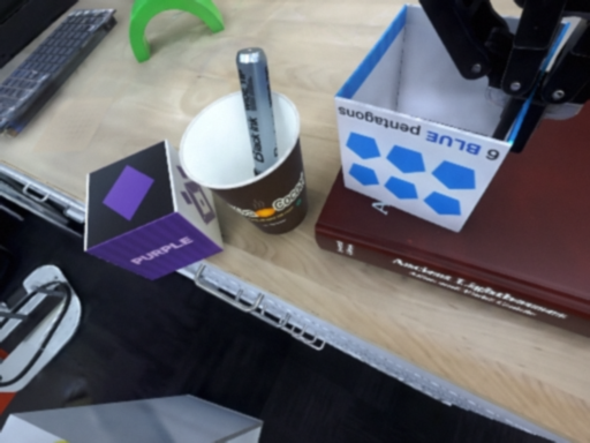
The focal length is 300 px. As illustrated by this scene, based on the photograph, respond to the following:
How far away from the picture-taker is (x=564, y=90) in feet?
0.425

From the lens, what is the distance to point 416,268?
0.220 m

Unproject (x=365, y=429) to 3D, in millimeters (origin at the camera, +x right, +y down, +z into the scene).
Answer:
(216, 634, 924)

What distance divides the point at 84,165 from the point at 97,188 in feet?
0.634

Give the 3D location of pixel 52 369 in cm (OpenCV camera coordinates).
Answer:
(-100.8, 61.5, 126.0)

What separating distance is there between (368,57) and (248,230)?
18.6 cm

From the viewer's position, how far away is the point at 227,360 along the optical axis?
1111 mm

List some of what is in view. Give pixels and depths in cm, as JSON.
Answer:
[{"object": "marker", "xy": [256, 106], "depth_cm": 21.3}, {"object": "dark grey keyboard", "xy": [19, 104], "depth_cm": 48.0}, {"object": "green arch block", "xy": [142, 9], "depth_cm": 43.1}]

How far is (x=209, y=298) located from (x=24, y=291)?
39.44 inches

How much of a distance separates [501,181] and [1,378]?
1871 millimetres

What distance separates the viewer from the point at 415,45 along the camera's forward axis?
0.699 feet

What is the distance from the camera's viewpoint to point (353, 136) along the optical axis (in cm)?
19.0

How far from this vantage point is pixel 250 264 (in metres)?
0.286

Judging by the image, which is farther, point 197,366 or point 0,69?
point 197,366

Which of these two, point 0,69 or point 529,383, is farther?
point 0,69

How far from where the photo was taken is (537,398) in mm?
196

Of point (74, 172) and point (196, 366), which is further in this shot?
point (196, 366)

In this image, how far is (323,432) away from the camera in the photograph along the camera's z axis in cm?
94.7
